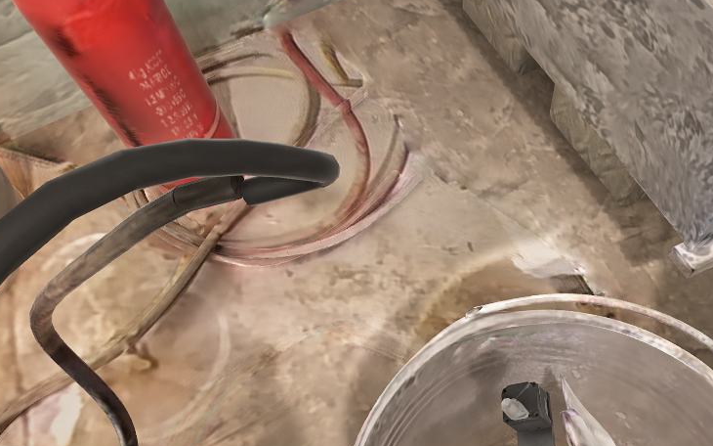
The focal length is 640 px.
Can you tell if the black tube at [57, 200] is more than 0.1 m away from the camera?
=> yes
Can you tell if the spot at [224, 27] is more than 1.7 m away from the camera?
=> no
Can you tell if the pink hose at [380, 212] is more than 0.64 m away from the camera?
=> yes
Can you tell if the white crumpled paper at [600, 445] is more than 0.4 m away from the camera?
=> yes
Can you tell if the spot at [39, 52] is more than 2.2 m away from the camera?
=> no
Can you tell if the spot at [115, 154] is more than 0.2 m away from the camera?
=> yes
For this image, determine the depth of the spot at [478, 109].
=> 1.020 m
